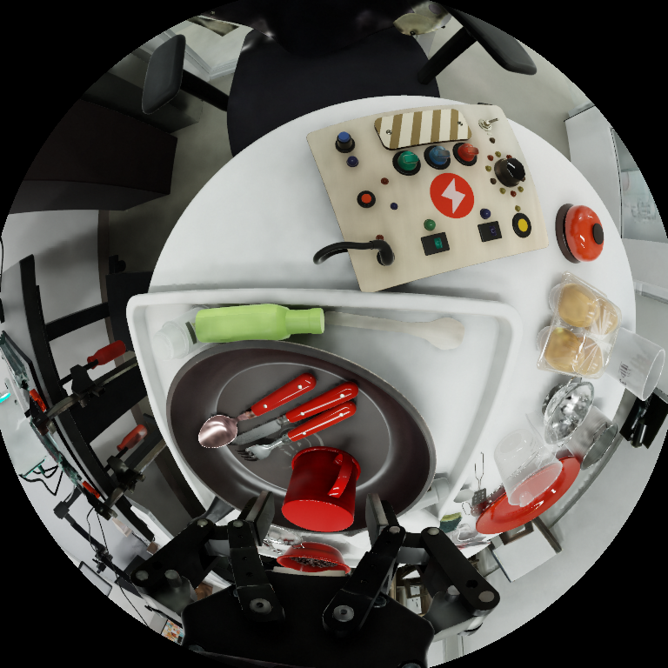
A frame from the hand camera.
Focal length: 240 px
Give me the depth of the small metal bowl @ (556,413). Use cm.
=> 22.6 centimeters.
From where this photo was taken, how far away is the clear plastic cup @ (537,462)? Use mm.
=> 169 millimeters.
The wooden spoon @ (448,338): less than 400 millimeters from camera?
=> Yep.
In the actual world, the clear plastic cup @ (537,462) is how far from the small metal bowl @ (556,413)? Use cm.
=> 11.4 centimeters.
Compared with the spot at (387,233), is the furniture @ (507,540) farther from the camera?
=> Yep.
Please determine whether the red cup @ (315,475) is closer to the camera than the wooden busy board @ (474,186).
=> Nope.
